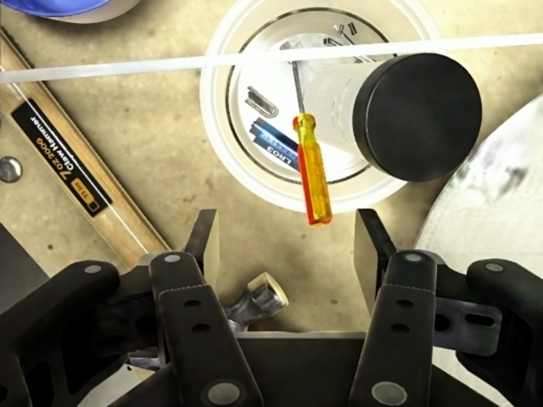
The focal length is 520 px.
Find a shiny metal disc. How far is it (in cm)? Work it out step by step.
Location: (7, 174)
Edge pixels: (11, 157), (11, 182)
Size in pixels = 182 - 157 = 25 px
Actual size ≈ 1.5 cm
Distance = focal length · actual size / size in pixels = 520 · 1.5 / 25 = 31.2 cm
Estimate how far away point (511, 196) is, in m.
0.26
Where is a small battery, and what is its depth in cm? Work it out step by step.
Location: (278, 139)
Edge pixels: (271, 154), (285, 134)
Size in pixels = √((285 - 271)² + (154 - 134)²) = 24 px
Actual size ≈ 1.4 cm
Distance = focal length · actual size / size in pixels = 520 · 1.4 / 24 = 30.3 cm
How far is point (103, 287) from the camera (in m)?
0.12
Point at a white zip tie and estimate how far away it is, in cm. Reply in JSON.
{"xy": [217, 58], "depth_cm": 23.8}
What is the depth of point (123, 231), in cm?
29.7
